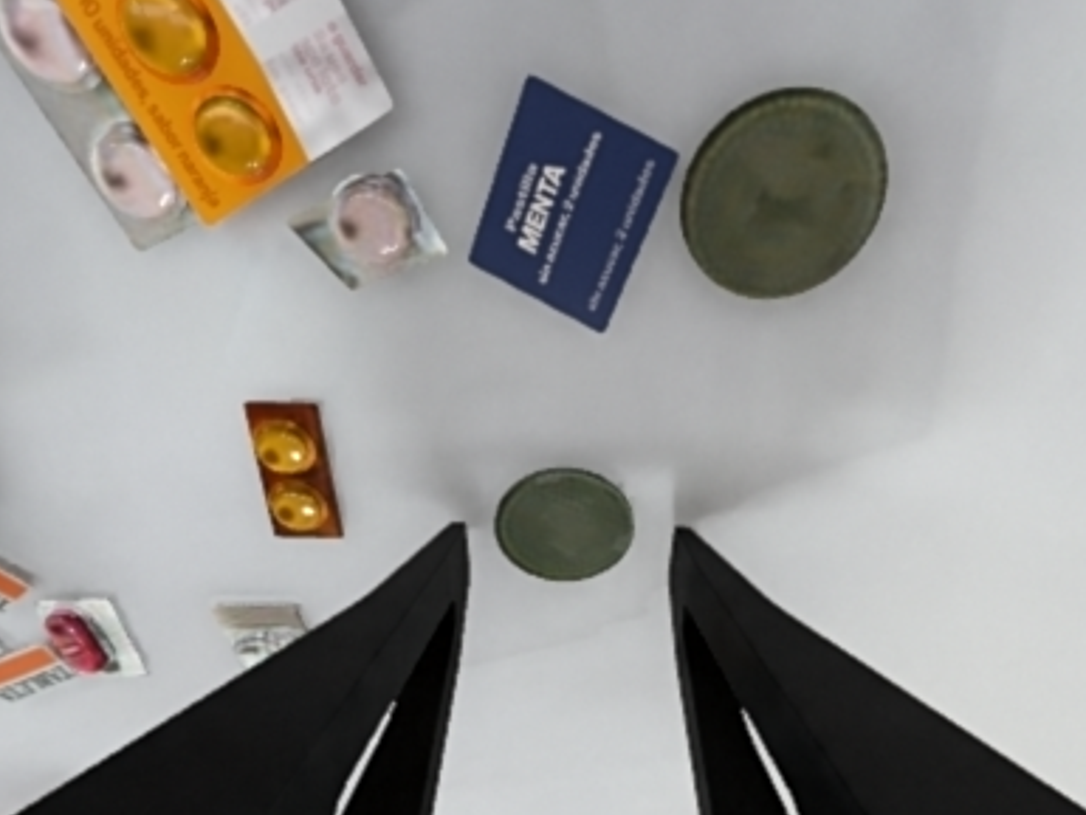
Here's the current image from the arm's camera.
Input: Tell me the distance between the camera and the dark green disc at pixel 540,534.
Output: roughly 0.122m
Input: width of the dark green disc at pixel 540,534?
Output: roughly 0.029m
